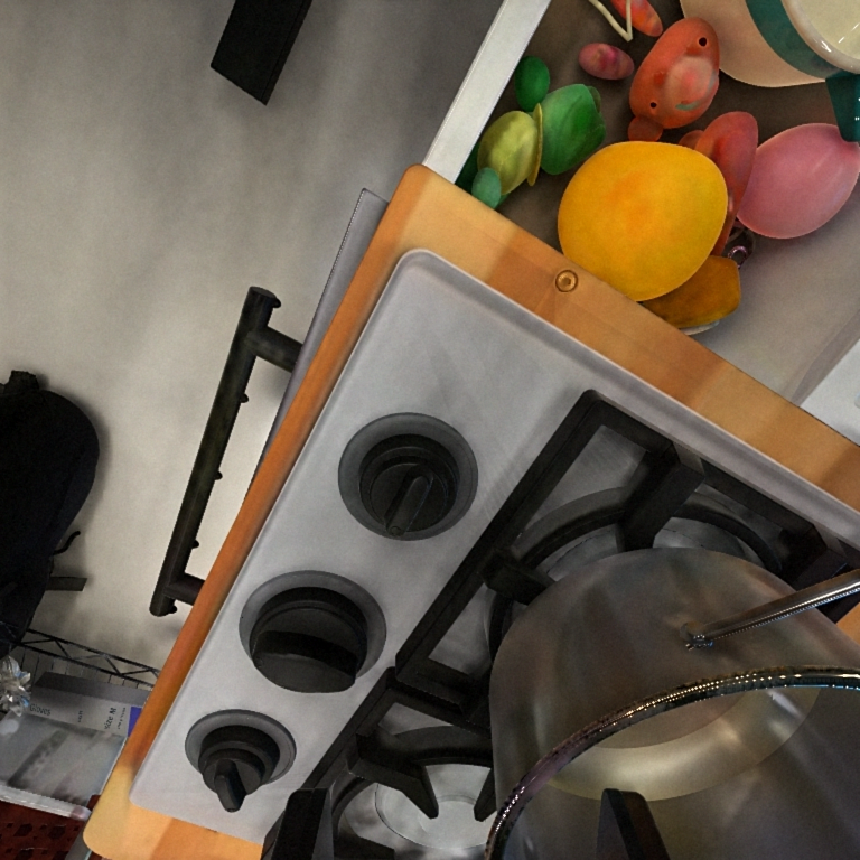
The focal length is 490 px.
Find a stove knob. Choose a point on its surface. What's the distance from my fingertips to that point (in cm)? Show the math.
Where the fingertips would meet: pixel (462, 803), depth ≈ 9.5 cm
Stove knob: pixel (422, 470), depth ≈ 15.4 cm
Forward = object depth - fingertip depth = 15.4 - 9.5 = 5.9 cm
Right of the fingertips ≈ -0.9 cm
Down from the fingertips ≈ -5.9 cm
Straight-line distance = sqrt(forward^2 + right^2 + down^2) = sqrt(5.9^2 + (-0.9)^2 + (-5.9)^2) = 8.4 cm
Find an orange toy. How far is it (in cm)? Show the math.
Location: (676, 90)
Opposite edges: (634, 78), (718, 81)
Size in pixels = sqrt((718 - 634)^2 + (81 - 78)^2) = 84 px
True size ≈ 3.1 cm
Depth = focal length * true size / size in pixels = 490 * 3.1 / 84 = 18.1 cm
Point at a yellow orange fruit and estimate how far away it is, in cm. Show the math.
Location: (610, 232)
Opposite edges: (579, 169), (709, 254)
Size in pixels = sqrt((709 - 579)^2 + (254 - 169)^2) = 155 px
True size ≈ 6.0 cm
Depth = focal length * true size / size in pixels = 490 * 6.0 / 155 = 19.0 cm
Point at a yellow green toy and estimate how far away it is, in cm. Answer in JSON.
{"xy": [499, 164], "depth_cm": 19.0}
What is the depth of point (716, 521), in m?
0.167
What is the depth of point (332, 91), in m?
0.622
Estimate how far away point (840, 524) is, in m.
0.185
